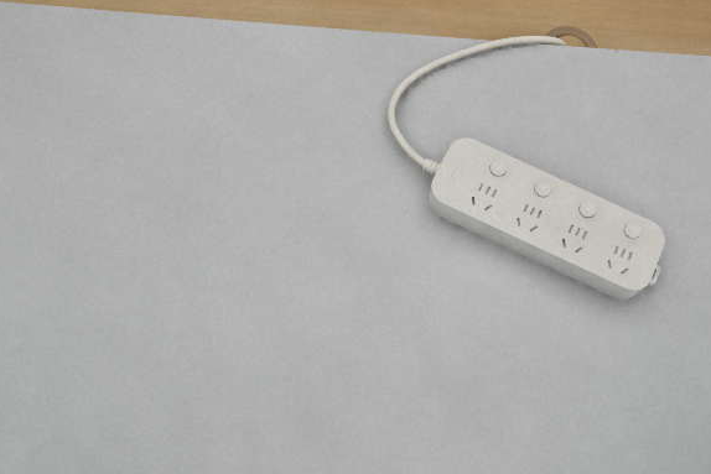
Guess how far the white power cord is from the lens. (Unit: m)
Maybe 0.573 metres.
is the white power strip over 0.03 metres wide
Write 1 for yes and 0 for no.
1
Checking: how far is the white power cord at (392,109) from the white power strip at (587,240) in m?
Estimated: 0.212 metres.
